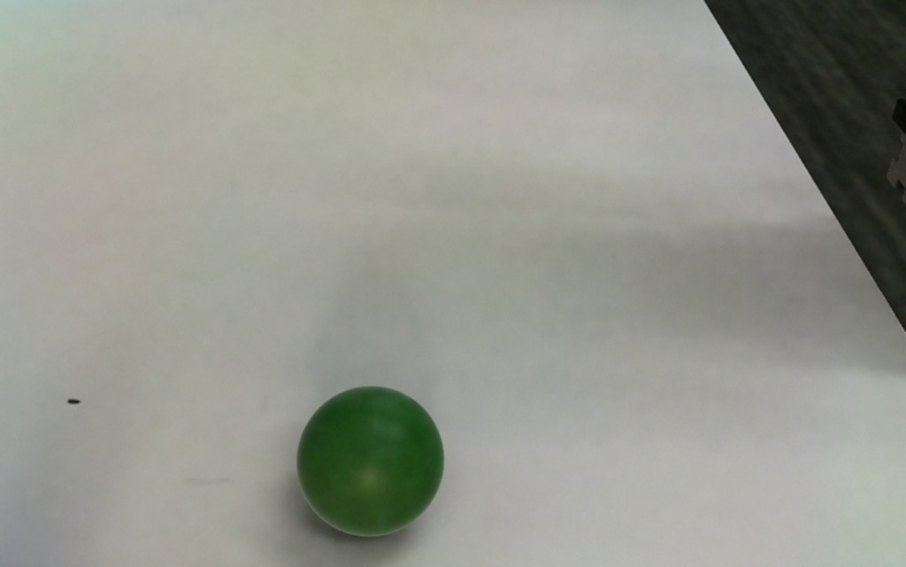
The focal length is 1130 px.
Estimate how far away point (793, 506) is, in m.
0.375
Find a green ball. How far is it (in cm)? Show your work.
Pixel: (386, 447)
Edge pixels: (370, 386), (370, 535)
Apparent size = 535 - 386 = 149 px
True size ≈ 4.3 cm
Depth = focal length · true size / apparent size = 1130 · 4.3 / 149 = 32.6 cm
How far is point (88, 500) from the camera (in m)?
0.347
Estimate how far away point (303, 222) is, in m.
0.488
